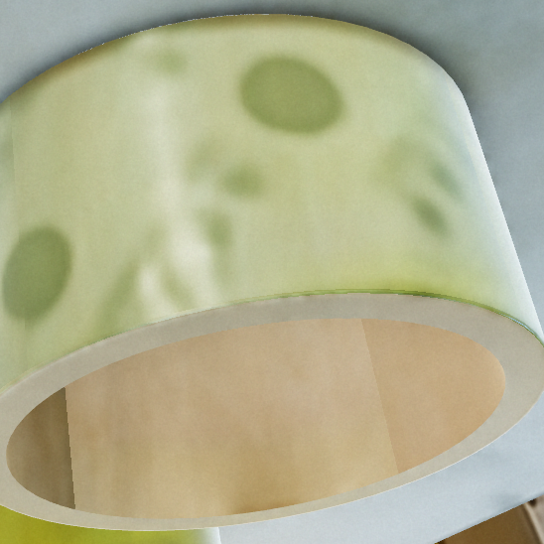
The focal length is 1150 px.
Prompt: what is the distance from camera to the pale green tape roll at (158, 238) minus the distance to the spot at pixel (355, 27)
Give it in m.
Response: -0.023

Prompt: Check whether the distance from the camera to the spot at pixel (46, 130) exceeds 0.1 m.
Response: yes

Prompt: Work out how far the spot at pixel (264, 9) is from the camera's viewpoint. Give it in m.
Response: 0.162

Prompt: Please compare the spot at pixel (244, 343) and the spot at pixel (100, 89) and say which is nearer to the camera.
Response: spot at pixel (100, 89)

